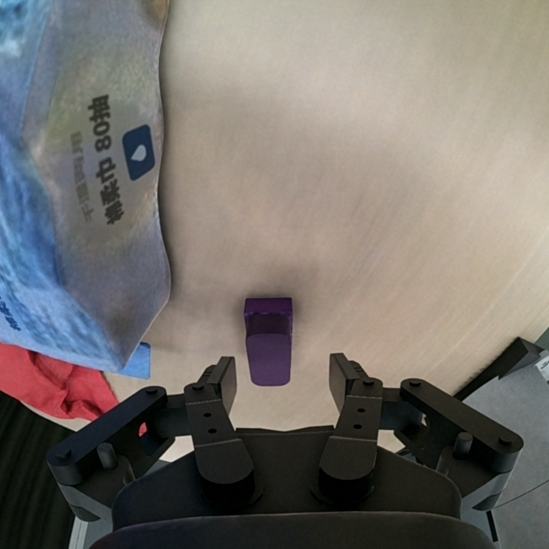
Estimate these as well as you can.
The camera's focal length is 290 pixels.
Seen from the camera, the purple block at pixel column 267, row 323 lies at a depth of 175 millimetres.
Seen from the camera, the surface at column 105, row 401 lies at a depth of 288 millimetres.
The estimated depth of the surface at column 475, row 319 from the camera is 213 millimetres.
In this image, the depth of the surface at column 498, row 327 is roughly 222 millimetres.
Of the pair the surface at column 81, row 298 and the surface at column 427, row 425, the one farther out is the surface at column 427, row 425.
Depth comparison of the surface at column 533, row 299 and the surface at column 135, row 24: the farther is the surface at column 533, row 299.
